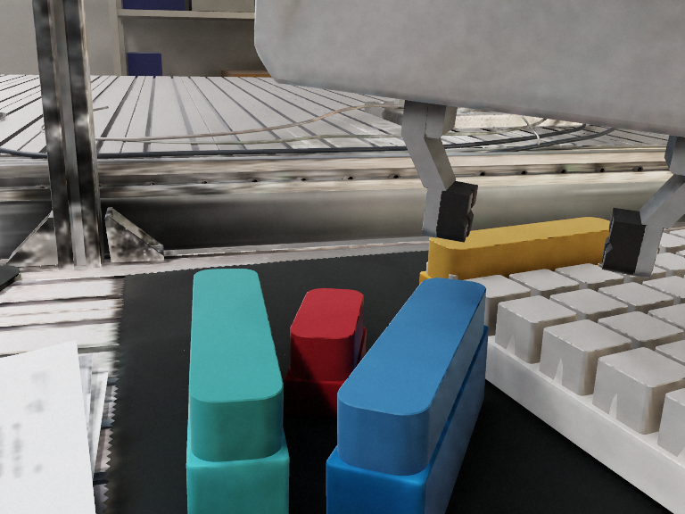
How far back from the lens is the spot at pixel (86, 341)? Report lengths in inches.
15.0 inches
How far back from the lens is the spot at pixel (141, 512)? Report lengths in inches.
9.6 inches
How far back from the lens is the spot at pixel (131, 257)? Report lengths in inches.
20.0 inches
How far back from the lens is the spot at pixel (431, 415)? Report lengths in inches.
8.1 inches
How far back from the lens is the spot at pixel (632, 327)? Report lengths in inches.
12.0 inches
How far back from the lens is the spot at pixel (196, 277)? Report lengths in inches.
12.1 inches
